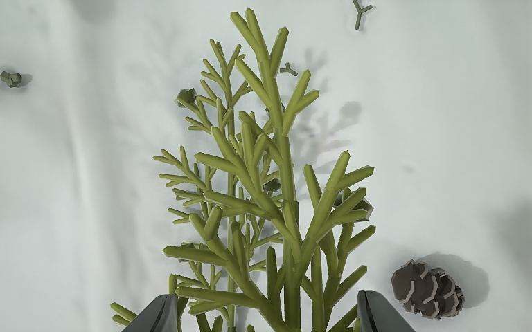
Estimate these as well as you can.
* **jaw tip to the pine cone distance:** 94 millimeters
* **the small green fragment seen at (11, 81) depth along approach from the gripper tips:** 120 millimeters
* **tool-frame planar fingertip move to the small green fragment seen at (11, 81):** Left: 96 millimeters / up: 2 millimeters
